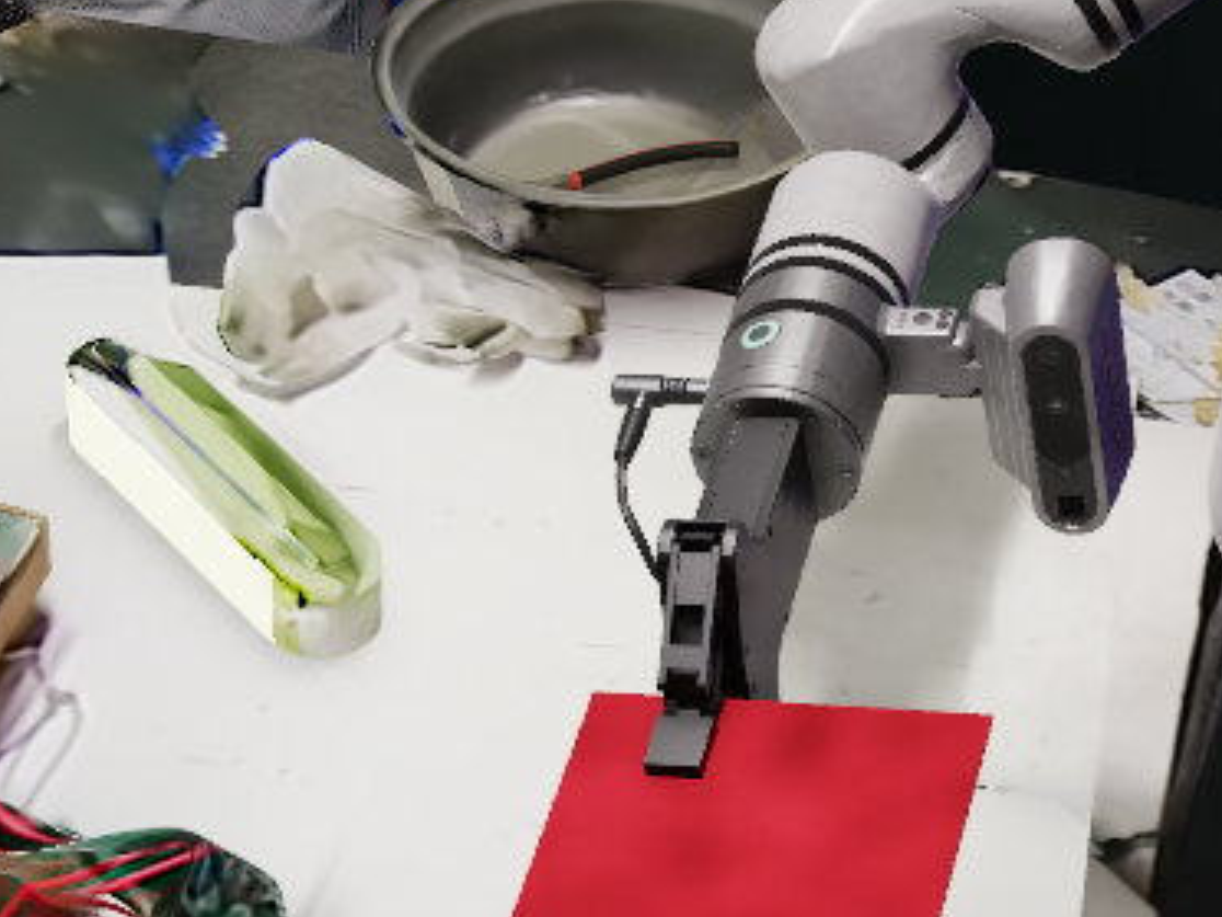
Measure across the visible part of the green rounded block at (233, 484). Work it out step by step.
Physical span: about 5.2 cm
Edges: (175, 545), (275, 442)
Span in pixels = sqrt((275 - 175)^2 + (545 - 442)^2) = 144 px
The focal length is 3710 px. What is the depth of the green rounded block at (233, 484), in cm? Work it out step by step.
Distance from the camera = focal length * physical span / span in pixels = 3710 * 5.2 / 144 = 134.0 cm
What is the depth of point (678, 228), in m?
1.43
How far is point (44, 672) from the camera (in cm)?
130.9
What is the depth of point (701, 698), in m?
1.12
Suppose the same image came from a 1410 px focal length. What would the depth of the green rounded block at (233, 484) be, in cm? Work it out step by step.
Distance from the camera = focal length * physical span / span in pixels = 1410 * 5.2 / 144 = 50.9 cm
